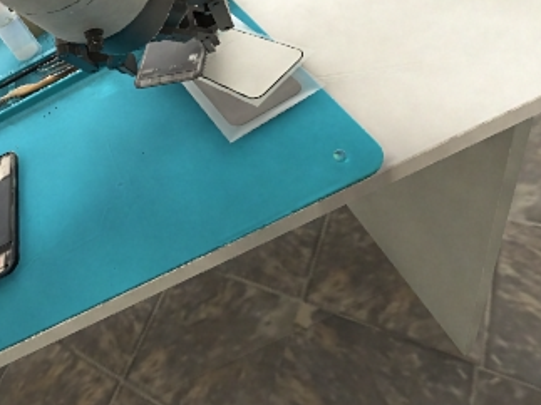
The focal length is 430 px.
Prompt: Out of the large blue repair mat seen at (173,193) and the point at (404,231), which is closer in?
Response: large blue repair mat seen at (173,193)

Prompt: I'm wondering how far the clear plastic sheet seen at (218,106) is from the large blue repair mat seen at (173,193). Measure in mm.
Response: 89

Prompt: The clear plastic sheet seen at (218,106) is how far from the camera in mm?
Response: 375

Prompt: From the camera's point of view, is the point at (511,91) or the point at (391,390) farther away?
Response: point at (391,390)

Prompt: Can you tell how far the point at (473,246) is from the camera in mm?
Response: 706

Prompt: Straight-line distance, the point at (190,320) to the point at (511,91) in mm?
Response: 965

